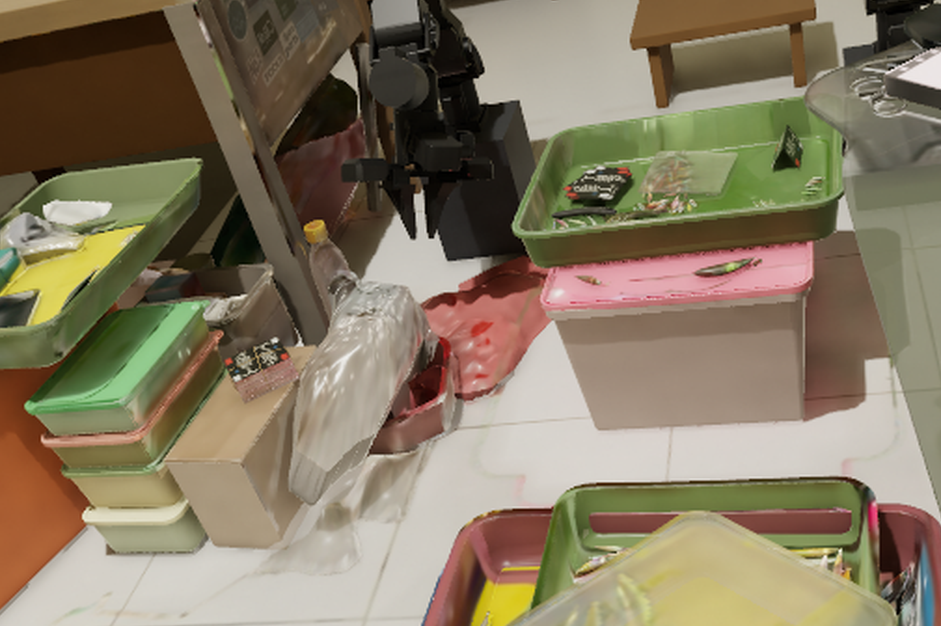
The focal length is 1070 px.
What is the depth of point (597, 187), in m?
1.298
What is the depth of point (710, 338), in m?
1.134
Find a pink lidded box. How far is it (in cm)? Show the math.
Location: (677, 271)
Edges: (542, 293), (813, 266)
Size in pixels = √((813 - 542)² + (293 - 266)²) = 272 px
Physical size ≈ 28.8 cm
Distance = focal length · physical size / size in pixels = 1070 · 28.8 / 272 = 113.3 cm
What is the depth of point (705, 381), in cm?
117.7
